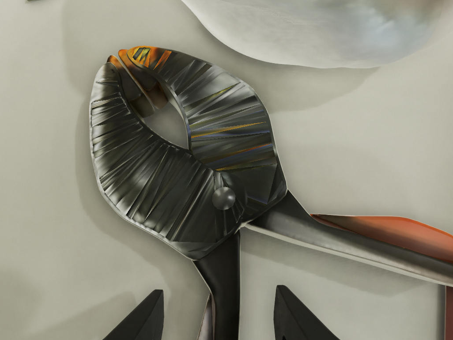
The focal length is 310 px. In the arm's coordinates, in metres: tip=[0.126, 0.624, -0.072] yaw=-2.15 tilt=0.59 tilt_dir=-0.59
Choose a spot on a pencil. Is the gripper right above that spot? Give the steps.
Pencil: pixel (450, 293)
Where the gripper would land: (219, 294)
Error right in the picture ≈ 0.094 m
Error up in the picture ≈ 0.002 m
Picture right, in the arm's axes = (cos(yaw), sin(yaw)) = (cos(-2.15), sin(-2.15)) = (-0.547, -0.837)
Picture up, in the arm's axes = (-sin(yaw), cos(yaw)) = (0.837, -0.547)
Move = error right × picture right + error up × picture up = 0.094 × (-0.547, -0.837) + 0.002 × (0.837, -0.547) = (-0.050, -0.080) m
Target = tip + move = (0.126, 0.624) + (-0.050, -0.080) = (0.076, 0.544) m
Length of the move = √((-0.050)² + (-0.080)²) = 0.094 m
Lined up (within 0.02 m)? 0.094 ≥ 0.02, so no
